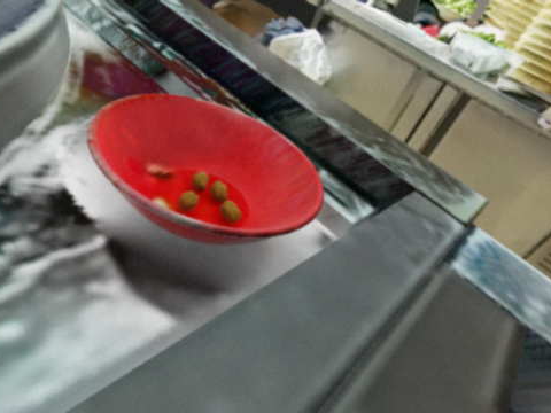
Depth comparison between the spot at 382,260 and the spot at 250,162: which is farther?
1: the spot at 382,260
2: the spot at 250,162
2
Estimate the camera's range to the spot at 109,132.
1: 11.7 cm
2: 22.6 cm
2
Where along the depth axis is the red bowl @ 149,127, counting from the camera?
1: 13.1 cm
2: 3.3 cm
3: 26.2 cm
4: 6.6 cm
3
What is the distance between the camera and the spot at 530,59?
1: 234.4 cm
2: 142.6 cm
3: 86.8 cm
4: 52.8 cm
2
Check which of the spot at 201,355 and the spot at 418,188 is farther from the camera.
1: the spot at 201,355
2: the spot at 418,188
2
